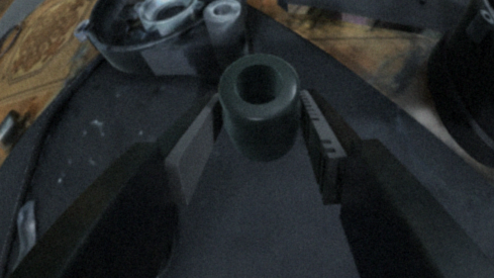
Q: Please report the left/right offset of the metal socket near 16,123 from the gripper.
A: 240 millimetres to the left
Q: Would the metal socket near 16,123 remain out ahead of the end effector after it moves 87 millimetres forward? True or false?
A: false
